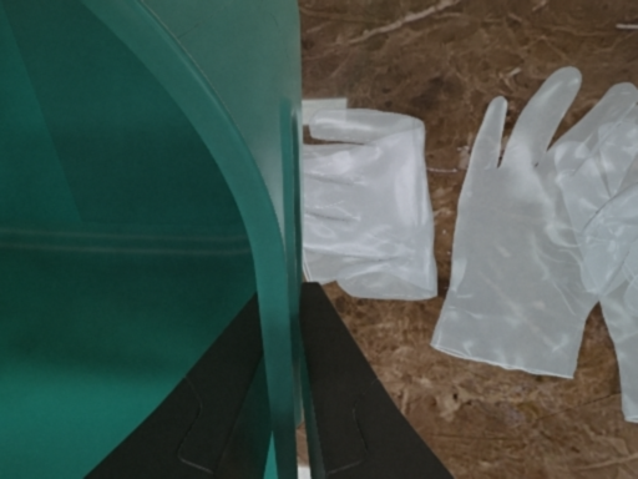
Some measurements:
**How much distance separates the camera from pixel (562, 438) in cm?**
Approx. 33.5 centimeters.

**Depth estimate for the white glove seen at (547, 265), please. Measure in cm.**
Approx. 33.7 centimeters.

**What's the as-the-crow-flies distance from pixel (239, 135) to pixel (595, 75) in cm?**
Approx. 38.3 centimeters.

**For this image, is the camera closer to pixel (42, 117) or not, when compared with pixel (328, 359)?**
No.

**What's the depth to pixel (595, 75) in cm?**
Approx. 34.7 centimeters.

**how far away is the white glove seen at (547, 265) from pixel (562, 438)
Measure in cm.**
Approx. 12.3 centimeters.

